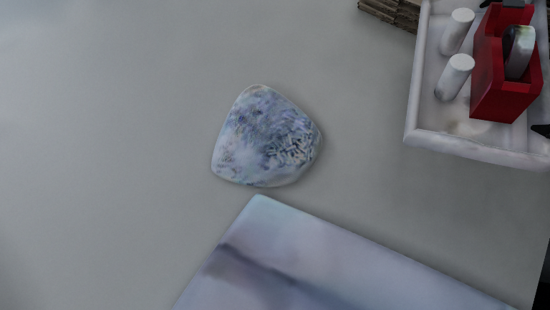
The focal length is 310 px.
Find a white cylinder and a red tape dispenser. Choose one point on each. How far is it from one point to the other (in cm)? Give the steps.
White cylinder: at (462, 68), depth ≈ 45.8 cm
Red tape dispenser: at (507, 48), depth ≈ 49.4 cm
Gap across the image ≈ 10.2 cm
Depth gap = 49.4 − 45.8 = 3.6 cm
Total distance = √(gap across the image² + depth gap²) = √(10.2² + 3.6²) = 10.8 cm
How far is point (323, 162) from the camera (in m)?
0.640
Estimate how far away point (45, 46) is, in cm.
85.8
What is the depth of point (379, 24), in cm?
82.2
